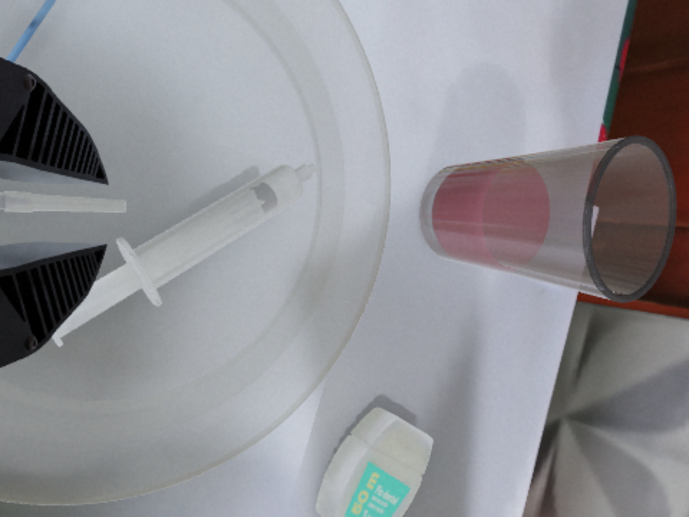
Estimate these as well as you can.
The jaws are nearer to one of the clear cup seen at (510, 214) and the blue cotton swab seen at (27, 35), namely the blue cotton swab.
To be in line with the syringe seen at (157, 256), the fingertips should slide 1.9 cm to the right.
The sideways and vertical offset from the gripper's axis to pixel (561, 50) is 21.3 cm to the right and 10.2 cm up.
